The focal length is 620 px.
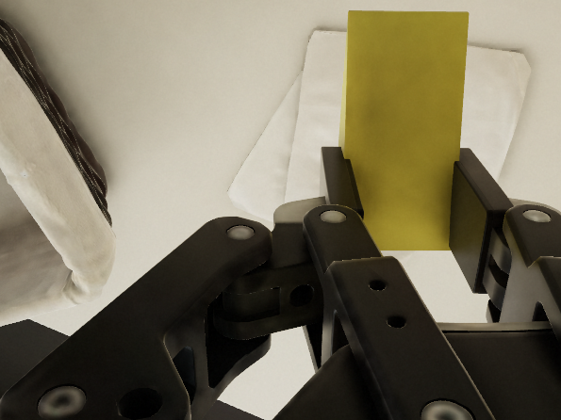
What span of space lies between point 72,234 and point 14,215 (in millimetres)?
107

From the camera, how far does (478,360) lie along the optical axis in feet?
0.29

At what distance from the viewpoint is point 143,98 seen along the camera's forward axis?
35.0cm

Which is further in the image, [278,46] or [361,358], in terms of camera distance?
[278,46]

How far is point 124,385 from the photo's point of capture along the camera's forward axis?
0.08m

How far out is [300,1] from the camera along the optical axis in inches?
12.68

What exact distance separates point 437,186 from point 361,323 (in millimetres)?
79

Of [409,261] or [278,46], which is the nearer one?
[278,46]

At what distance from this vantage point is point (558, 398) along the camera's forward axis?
8.2 cm

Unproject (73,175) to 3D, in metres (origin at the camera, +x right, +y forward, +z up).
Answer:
(-0.102, 0.306, 0.017)

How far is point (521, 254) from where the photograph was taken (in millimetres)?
112

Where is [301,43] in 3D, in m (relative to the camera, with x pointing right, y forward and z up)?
(0.011, 0.334, 0.090)

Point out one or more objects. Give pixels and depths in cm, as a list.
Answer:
- yellow block (402, 191): 15.6 cm

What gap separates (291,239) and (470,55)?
249mm

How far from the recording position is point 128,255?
40.7cm

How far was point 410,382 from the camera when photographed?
7.5 centimetres

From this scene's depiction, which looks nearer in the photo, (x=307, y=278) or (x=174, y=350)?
(x=174, y=350)

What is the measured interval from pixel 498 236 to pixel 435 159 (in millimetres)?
32
